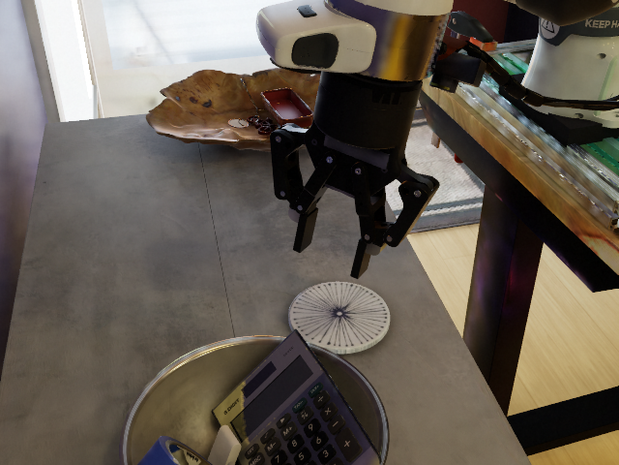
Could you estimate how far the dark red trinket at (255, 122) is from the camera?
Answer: 42.7 inches.
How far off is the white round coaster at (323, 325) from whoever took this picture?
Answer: 29.1 inches.
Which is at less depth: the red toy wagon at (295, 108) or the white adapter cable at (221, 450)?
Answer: The white adapter cable.
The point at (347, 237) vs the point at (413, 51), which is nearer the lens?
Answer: The point at (413, 51).
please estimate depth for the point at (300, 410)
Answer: 22.6 inches.
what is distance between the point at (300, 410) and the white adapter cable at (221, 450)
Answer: 2.9 inches.
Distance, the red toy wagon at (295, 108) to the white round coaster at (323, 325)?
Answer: 17.0 inches.
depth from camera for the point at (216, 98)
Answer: 44.1 inches.
